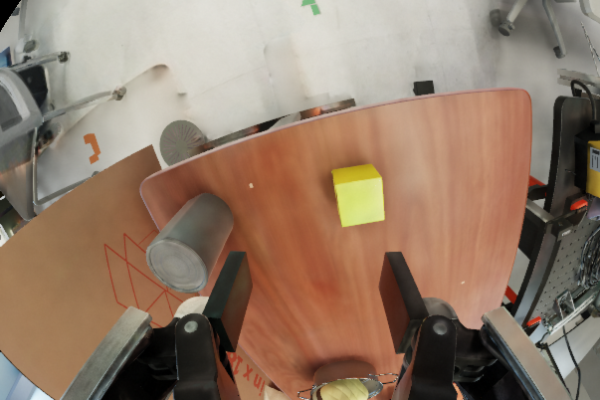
Input: Does the TCP fall short of the yellow cube @ (x=358, y=198) after 100 millimeters along its heading? Reply YES or NO.
Output: NO
Input: By how much, and which way, is the grey cylinder @ (x=193, y=240) off to the side of the gripper? Report lengths in mm. Number only. Use signs: + is right.
Output: -70
Input: Work out how far the gripper fingertips are from the yellow stop box @ (x=593, y=177). Report lengths in mm. Number only.
Output: 373
Input: What's the remaining forward stroke to the yellow striped toy @ (x=348, y=394)? Report lengths in mm. Number only.
Output: 34
Input: Which way is the yellow cube @ (x=358, y=198) from the gripper, left or right?
Output: right
Input: Is the metal pot @ (x=331, y=370) on the left or right of the gripper as seen in the photo?
Output: right
Input: Range to the metal pot @ (x=331, y=370)? Report lengths in mm. Number only.
Output: 280
